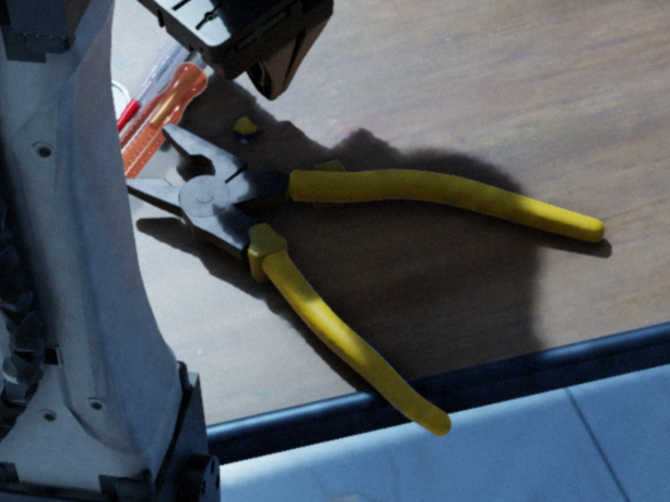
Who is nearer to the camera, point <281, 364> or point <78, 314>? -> Point <78, 314>
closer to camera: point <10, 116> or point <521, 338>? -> Point <10, 116>
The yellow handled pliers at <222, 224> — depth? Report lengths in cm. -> 77.0 centimeters
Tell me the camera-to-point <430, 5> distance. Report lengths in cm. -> 86.7 centimeters
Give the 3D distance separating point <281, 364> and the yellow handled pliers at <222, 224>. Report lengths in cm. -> 7.6 centimeters
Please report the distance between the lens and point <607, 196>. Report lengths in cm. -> 78.9 centimeters
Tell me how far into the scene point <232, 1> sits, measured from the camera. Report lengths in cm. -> 71.9 centimeters
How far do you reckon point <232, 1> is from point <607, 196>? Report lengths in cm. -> 21.5 centimeters
